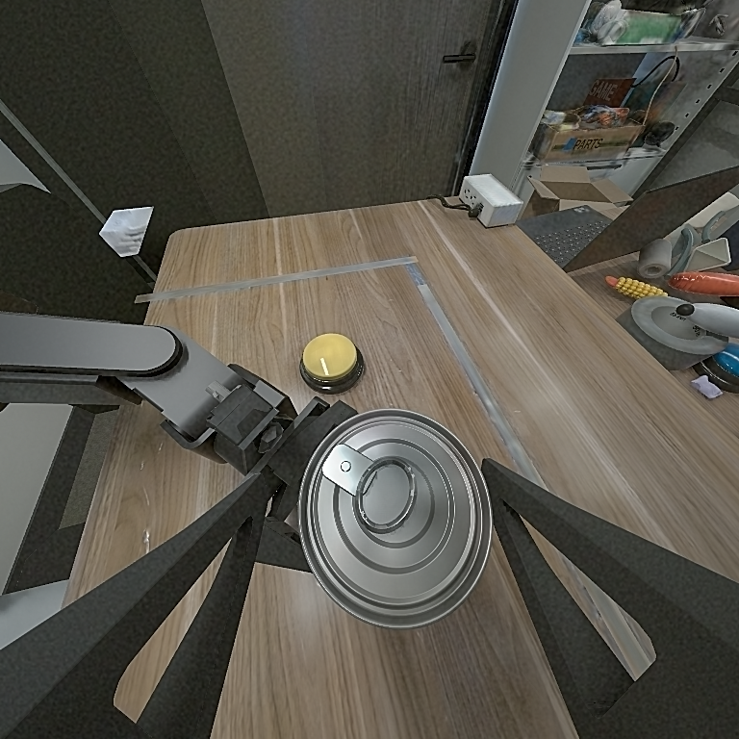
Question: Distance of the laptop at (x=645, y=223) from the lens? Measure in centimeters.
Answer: 48.0 cm

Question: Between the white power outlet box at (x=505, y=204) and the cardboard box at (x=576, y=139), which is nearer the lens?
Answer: the white power outlet box

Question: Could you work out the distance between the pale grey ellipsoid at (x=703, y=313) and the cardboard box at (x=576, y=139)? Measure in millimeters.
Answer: 1381 mm

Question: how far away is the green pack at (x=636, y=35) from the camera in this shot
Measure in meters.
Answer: 1.014 m

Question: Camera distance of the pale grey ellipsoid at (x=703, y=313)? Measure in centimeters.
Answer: 41.1 cm

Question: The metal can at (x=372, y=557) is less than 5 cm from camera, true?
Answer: no

